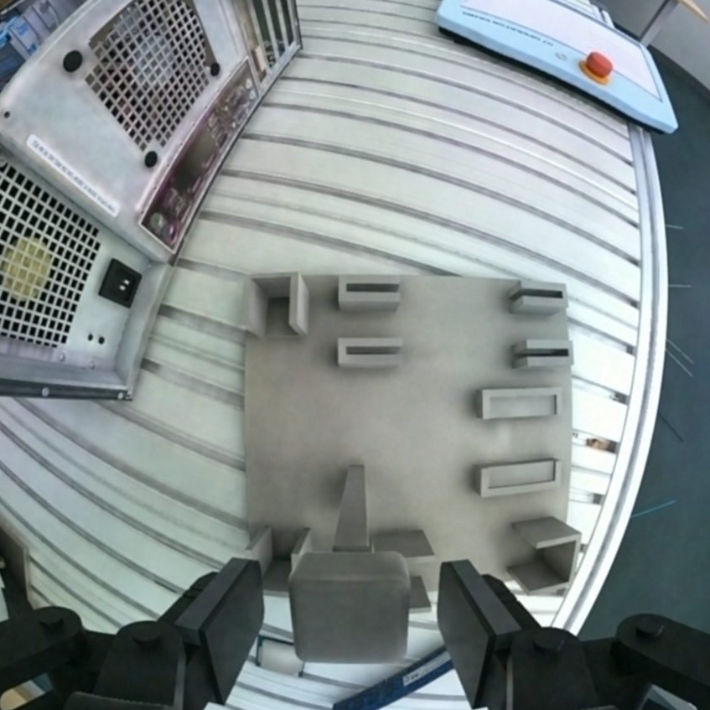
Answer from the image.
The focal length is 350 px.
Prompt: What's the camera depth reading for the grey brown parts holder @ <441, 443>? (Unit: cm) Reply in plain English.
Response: The grey brown parts holder @ <441, 443> appears at a camera distance of 20.5cm.

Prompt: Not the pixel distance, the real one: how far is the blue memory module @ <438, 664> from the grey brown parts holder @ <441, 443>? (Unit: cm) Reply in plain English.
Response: Between the blue memory module @ <438, 664> and the grey brown parts holder @ <441, 443>, the distance is 16.4cm.

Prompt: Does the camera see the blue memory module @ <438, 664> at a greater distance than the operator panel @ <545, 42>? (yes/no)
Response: no

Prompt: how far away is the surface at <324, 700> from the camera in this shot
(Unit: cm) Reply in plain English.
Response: The camera is separated from the surface at <324, 700> by 18.5cm.

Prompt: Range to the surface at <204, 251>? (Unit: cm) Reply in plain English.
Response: The camera depth at the surface at <204, 251> is 23.0cm.

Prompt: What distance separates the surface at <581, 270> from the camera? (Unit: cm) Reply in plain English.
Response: The camera is separated from the surface at <581, 270> by 22.6cm.

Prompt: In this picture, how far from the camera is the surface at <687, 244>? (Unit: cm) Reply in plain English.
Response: The camera sees the surface at <687, 244> at a depth of 107.4cm.

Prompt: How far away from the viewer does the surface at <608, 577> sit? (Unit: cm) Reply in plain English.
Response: The z-distance from the camera to the surface at <608, 577> is 91.0cm.

